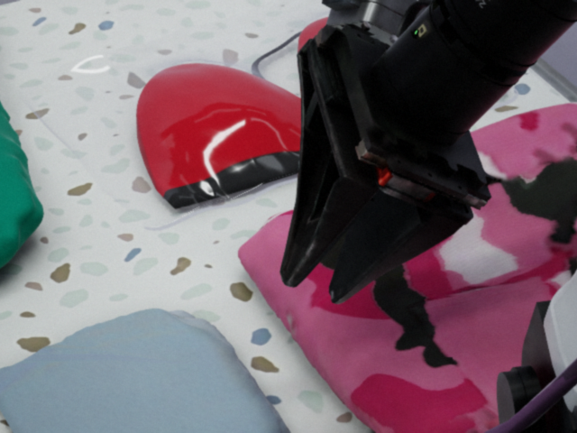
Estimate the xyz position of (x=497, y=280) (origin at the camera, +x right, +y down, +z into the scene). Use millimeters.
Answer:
(117, 36, 970)

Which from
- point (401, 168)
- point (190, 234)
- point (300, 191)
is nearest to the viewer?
point (401, 168)

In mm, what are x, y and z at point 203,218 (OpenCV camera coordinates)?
(-55, 1, 1105)

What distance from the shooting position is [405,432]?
2.908ft

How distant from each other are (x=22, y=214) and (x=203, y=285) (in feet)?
0.388

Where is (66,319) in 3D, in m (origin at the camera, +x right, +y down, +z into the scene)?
(-0.132, 0.061, 1.023)

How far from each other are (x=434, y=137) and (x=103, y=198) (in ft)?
1.114

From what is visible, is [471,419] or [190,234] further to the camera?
[190,234]

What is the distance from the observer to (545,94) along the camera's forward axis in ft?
3.994

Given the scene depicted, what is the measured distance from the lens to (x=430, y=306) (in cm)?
95.3

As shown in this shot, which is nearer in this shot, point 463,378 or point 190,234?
point 463,378

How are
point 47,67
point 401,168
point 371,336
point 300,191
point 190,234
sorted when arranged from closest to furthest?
point 401,168 < point 300,191 < point 371,336 < point 190,234 < point 47,67

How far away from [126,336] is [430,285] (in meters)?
0.175

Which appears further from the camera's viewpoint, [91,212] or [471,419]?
[91,212]

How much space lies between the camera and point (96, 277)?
105.7cm

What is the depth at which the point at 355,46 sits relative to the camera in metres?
0.871

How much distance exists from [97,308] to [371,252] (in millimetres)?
217

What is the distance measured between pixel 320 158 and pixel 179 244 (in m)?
0.218

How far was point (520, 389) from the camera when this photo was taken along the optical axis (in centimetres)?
75.2

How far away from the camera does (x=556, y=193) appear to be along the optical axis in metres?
1.032

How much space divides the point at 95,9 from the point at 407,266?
1.530 ft

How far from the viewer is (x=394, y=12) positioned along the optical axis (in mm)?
924

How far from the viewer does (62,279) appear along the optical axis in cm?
105.6
